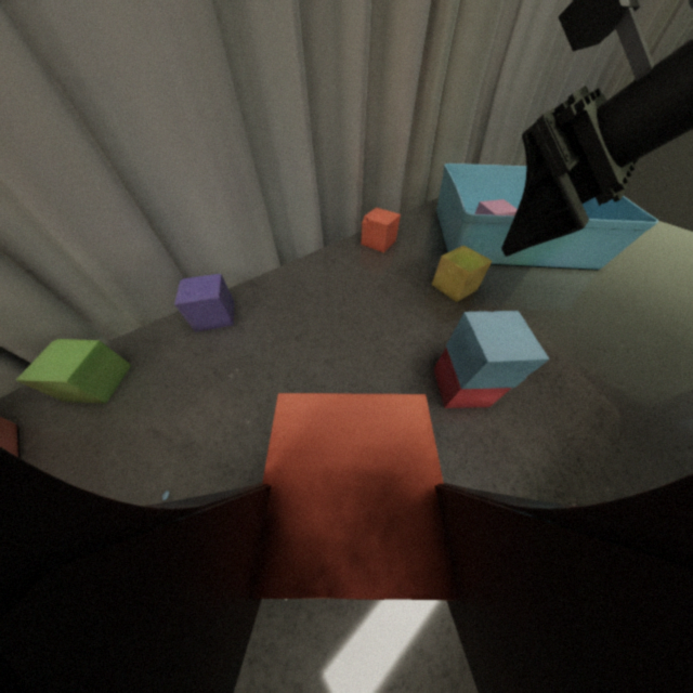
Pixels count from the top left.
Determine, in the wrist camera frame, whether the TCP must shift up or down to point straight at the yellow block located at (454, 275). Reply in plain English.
In the picture, up.

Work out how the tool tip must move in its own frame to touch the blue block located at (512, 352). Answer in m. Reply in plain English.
Move 0.155 m to the right, 0.011 m up and 0.138 m forward.

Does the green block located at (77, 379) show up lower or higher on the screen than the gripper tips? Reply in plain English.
In the photo, the green block located at (77, 379) appears higher than the gripper tips.

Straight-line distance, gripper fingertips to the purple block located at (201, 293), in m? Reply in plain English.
My estimate: 0.364 m.

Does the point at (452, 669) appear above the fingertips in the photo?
No.

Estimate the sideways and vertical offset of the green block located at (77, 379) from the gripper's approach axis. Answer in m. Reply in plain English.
The in-plane displacement from the gripper axis to the green block located at (77, 379) amounts to 0.318 m to the left and 0.039 m down.

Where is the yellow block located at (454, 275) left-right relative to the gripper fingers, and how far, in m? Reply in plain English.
About 0.182 m to the right.

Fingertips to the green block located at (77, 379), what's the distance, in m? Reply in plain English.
It's 0.368 m.

